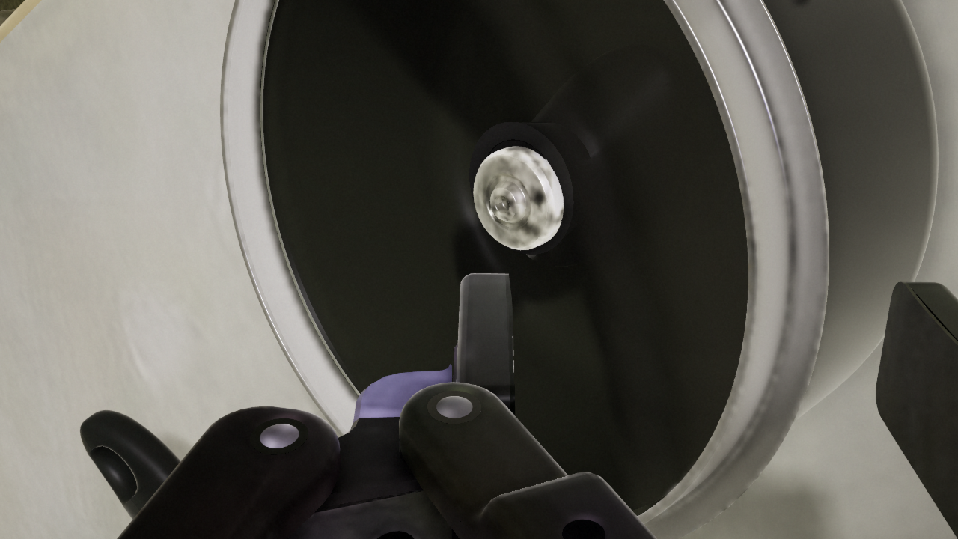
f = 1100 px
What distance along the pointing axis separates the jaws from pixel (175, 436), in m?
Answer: 0.271 m.
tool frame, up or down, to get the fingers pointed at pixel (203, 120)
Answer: Down.
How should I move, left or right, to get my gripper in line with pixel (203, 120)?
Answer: Left.
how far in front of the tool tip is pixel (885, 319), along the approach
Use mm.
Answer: 46 mm.
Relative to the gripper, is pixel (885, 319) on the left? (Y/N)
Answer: N.
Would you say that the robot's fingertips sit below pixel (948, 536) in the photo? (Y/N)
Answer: N.
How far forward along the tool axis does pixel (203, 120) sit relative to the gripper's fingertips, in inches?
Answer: 9.5 in.
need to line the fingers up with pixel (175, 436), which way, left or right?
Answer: Left.
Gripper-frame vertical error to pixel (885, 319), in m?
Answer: 0.022 m down.
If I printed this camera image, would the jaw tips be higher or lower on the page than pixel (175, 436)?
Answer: Higher.
